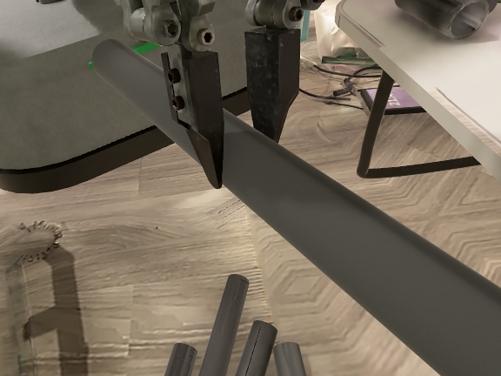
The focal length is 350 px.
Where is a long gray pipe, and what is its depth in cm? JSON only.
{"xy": [430, 287], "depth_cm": 9.3}
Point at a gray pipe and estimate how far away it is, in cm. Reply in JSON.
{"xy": [256, 359], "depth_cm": 35.1}
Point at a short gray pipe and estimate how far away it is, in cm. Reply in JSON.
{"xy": [185, 365], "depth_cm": 35.9}
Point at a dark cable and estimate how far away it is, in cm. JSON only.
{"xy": [339, 91], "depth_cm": 70.4}
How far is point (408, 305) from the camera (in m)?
0.095
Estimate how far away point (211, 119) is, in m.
0.130
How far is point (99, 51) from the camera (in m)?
0.239
